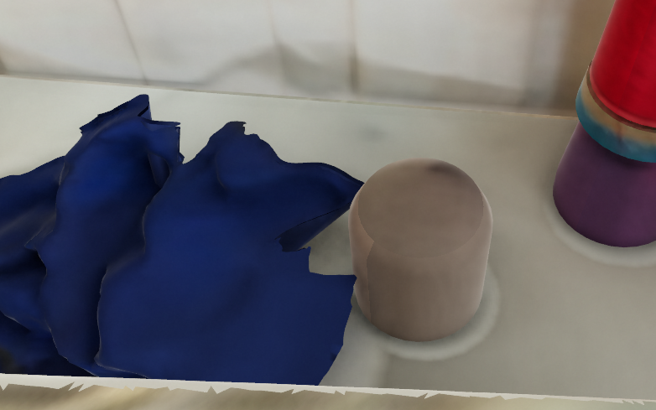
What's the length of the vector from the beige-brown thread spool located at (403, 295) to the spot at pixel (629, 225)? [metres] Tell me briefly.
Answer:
Somewhere around 0.132 metres.
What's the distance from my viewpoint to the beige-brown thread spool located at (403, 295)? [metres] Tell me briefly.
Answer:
Roughly 0.345 metres.
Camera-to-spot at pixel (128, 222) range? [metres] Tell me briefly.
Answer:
It's roughly 0.397 metres from the lens.
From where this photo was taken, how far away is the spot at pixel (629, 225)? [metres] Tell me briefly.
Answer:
Estimated at 0.390 metres.
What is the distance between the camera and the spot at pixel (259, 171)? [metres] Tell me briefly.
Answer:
The camera is 0.382 metres from the spot at pixel (259, 171).
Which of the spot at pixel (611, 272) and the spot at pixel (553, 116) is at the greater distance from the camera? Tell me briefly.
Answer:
The spot at pixel (553, 116) is further away.
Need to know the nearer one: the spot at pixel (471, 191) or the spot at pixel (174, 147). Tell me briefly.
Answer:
Pretty sure it's the spot at pixel (471, 191).
